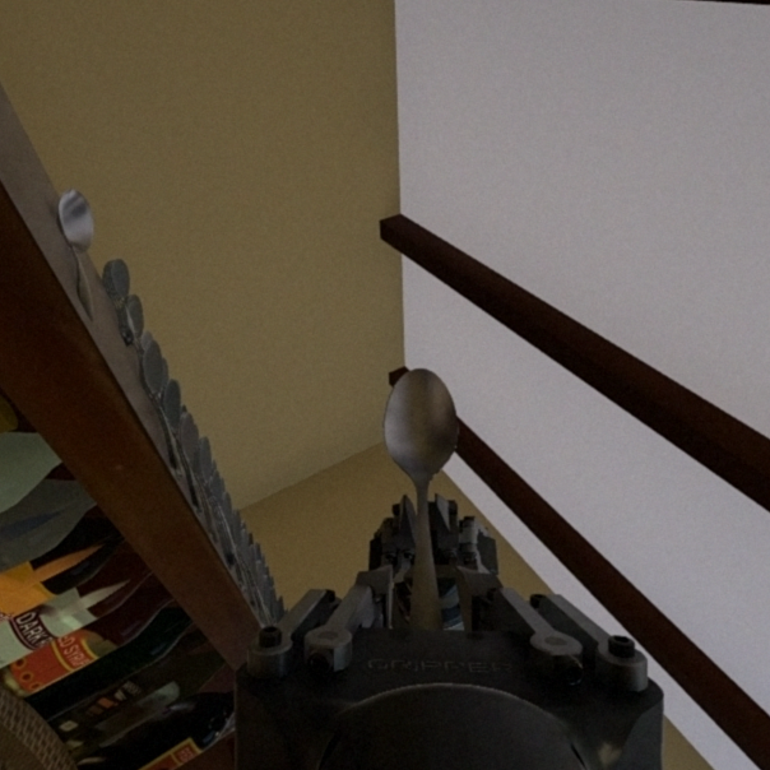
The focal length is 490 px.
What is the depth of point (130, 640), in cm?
65.5
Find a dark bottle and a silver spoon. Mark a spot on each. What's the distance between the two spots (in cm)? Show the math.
Dark bottle: pixel (209, 714), depth ≈ 73.7 cm
Silver spoon: pixel (432, 444), depth ≈ 29.1 cm
Offset in the image plane ≈ 50.2 cm
Depth offset = 73.7 − 29.1 = 44.6 cm
Straight-line distance = √(offset in the image plane² + depth offset²) = √(50.2² + 44.6²) = 67.2 cm
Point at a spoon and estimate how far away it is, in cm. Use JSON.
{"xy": [152, 384], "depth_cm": 48.9}
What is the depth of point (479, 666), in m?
0.113
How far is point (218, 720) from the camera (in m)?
0.741
